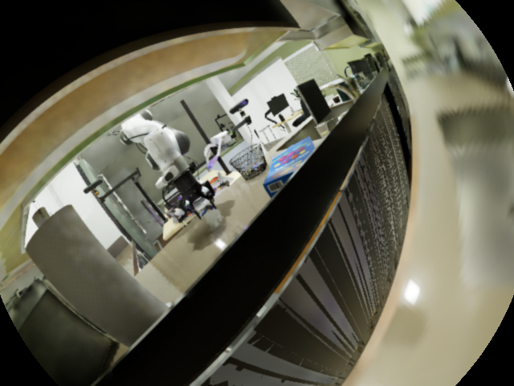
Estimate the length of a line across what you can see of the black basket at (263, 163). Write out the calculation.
True size ≈ 15.0 cm
Edges: (237, 171), (263, 154)
Apparent size = √((263 - 237)² + (171 - 154)²) = 31 px
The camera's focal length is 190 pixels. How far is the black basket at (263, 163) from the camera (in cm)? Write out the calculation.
Depth = focal length × true size / apparent size = 190 × 15.0 / 31 = 91.9 cm
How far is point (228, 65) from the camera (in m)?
0.591
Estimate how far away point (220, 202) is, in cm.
82.8
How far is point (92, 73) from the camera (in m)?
0.148
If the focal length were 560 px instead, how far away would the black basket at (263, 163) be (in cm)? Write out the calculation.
Depth = focal length × true size / apparent size = 560 × 15.0 / 31 = 271.0 cm
